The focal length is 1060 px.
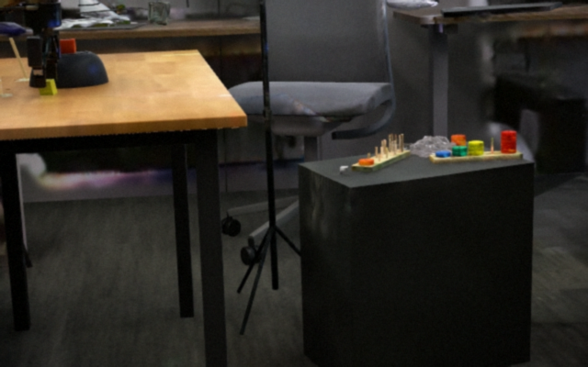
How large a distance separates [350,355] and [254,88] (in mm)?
1377

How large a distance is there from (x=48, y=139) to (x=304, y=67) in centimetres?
209.3

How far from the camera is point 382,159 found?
256.7cm

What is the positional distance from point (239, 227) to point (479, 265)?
1485 mm

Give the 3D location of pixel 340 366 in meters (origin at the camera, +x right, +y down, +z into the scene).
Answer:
(0.110, 0.433, 2.510)

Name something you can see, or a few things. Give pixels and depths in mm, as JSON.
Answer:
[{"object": "wooden pegboard", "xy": [386, 158], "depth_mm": 2574}, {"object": "stacking board", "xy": [518, 154], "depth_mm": 2559}]

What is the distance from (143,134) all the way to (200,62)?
81.0 cm

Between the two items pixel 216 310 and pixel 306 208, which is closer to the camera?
pixel 216 310

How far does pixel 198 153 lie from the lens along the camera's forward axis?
1854mm

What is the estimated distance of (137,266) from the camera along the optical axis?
3.531m

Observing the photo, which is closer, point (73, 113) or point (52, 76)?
point (73, 113)

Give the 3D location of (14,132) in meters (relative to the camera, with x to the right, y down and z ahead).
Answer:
(-0.460, -0.084, 1.746)

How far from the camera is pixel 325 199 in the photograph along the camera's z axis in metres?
2.480

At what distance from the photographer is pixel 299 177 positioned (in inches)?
103.06

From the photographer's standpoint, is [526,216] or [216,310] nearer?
[216,310]

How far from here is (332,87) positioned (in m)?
3.536

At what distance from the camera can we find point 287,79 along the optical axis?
386.3 centimetres

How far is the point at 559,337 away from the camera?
2.796 m
